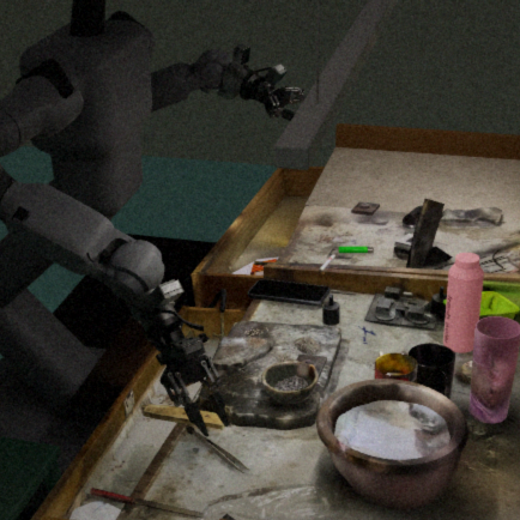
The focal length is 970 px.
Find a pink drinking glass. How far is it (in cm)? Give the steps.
Position in the image: (493, 382)
Edges: (485, 422), (500, 316)
Span in pixels = √((500 - 485)² + (422 - 316)²) = 107 px
Real span ≈ 18.5 cm
Distance from the camera = focal length · real span / span in pixels = 970 · 18.5 / 107 = 167.7 cm
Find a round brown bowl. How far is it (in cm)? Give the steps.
Position in the image: (419, 458)
Edges: (316, 415), (458, 465)
Span in pixels = √((458 - 316)² + (465 - 415)²) = 151 px
Real span ≈ 22.6 cm
Distance from the camera = focal length · real span / span in pixels = 970 · 22.6 / 151 = 145.2 cm
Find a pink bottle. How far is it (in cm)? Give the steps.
Position in the image: (463, 313)
Edges: (445, 307), (480, 310)
Span in pixels = √((480 - 445)² + (310 - 307)²) = 35 px
Real span ≈ 6.3 cm
Distance from the camera = focal length · real span / span in pixels = 970 · 6.3 / 35 = 174.6 cm
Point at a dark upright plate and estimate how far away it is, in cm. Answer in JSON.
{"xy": [428, 224], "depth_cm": 207.8}
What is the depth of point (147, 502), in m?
1.510
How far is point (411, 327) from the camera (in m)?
1.935
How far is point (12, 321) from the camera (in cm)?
243.1
